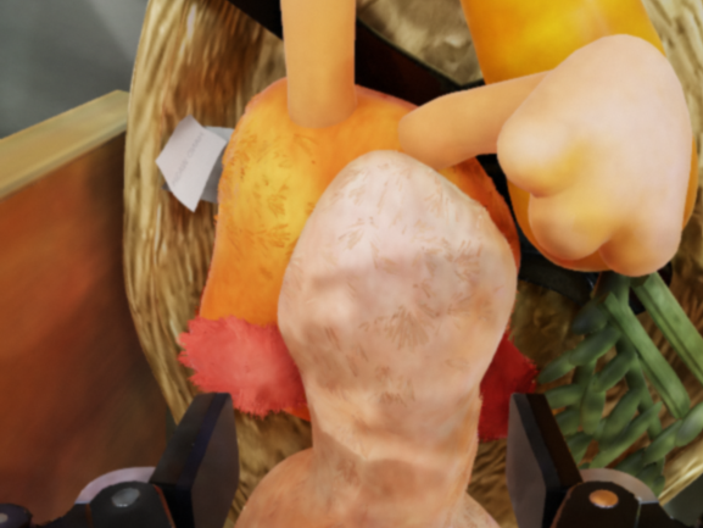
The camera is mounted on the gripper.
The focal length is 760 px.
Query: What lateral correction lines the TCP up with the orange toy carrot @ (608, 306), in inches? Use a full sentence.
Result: The sideways correction needed to align the end effector with the orange toy carrot @ (608, 306) is 2.2 in right.
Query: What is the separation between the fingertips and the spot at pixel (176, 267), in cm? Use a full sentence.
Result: The spot at pixel (176, 267) is located 8.5 cm from the end effector's fingertips.
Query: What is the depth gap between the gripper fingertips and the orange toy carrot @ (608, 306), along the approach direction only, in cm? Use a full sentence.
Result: The gripper's remaining advance to be level with the orange toy carrot @ (608, 306) is 1.9 cm.
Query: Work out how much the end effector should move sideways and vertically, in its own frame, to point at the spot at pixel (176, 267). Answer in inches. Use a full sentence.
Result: Aligning the claw with the spot at pixel (176, 267) in the tool frame takes 2.2 in left and 0.8 in up.
